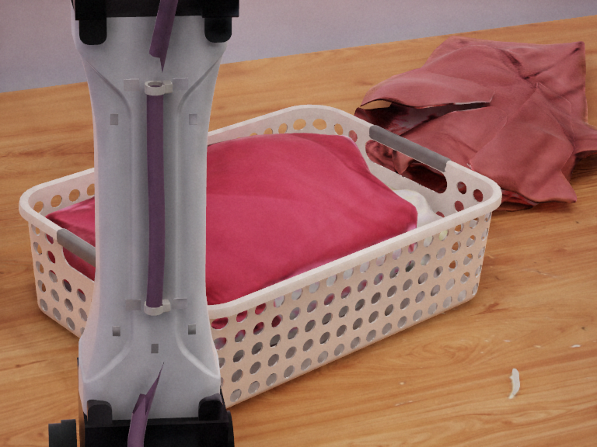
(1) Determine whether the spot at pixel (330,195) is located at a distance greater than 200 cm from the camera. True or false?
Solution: False
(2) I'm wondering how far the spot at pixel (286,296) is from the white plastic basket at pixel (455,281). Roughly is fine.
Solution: 17 cm
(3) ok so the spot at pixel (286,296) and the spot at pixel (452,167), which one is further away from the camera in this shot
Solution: The spot at pixel (452,167)
